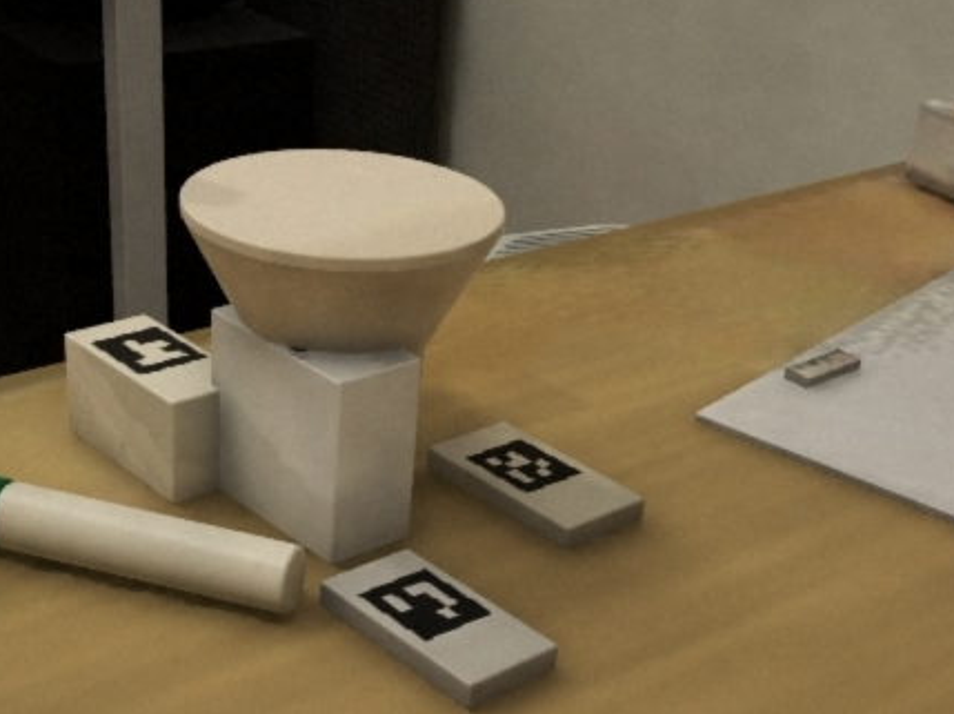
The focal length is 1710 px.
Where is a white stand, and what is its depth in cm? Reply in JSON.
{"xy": [345, 285], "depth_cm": 45.2}
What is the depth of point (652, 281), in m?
0.705
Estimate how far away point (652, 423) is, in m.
0.590
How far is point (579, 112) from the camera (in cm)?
135.0
